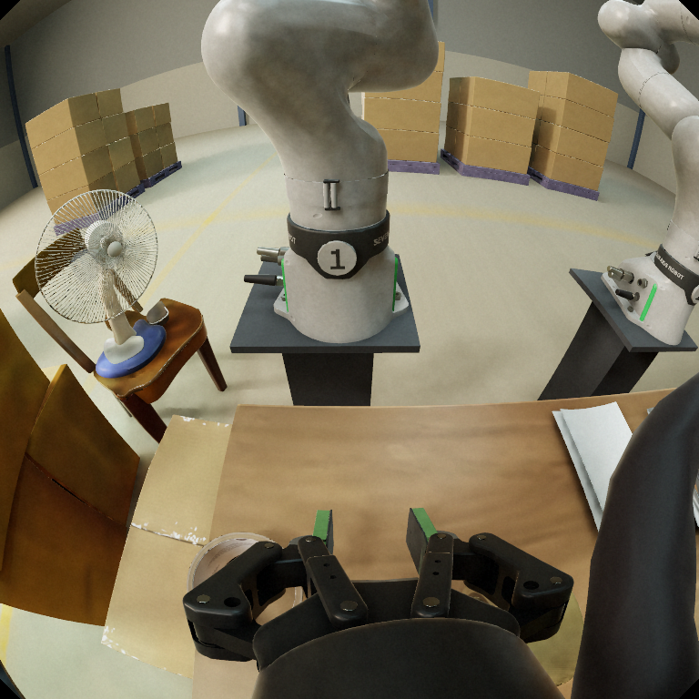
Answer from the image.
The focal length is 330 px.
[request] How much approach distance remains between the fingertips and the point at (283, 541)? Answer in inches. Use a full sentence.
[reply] Moving straight along its axis, the tool tip reaches the level of the point at (283, 541) after 3in.
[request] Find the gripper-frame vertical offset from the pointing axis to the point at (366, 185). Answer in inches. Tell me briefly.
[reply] The gripper should go 11in up.
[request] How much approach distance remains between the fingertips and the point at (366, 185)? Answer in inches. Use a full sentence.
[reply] Moving straight along its axis, the tool tip reaches the level of the point at (366, 185) after 4in.
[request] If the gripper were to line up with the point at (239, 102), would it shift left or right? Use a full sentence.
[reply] In this image, the point at (239, 102) sits on the gripper's left.
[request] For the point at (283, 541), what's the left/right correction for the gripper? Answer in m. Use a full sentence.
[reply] The arm's lateral step to align the jaws with the point at (283, 541) is 0.07m left.
